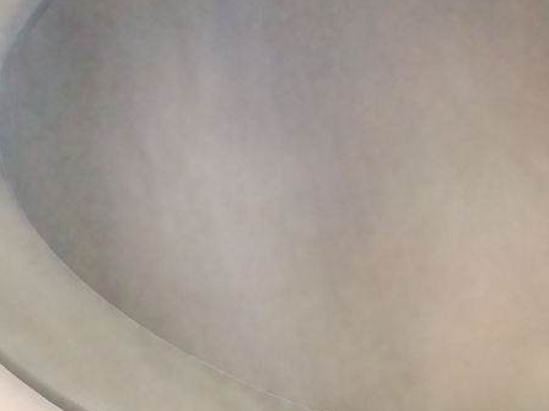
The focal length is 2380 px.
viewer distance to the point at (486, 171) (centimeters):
30.8
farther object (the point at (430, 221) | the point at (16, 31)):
point at (430, 221)
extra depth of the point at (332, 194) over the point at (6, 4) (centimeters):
4.0
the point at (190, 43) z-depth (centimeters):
28.8
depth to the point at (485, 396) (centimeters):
29.4
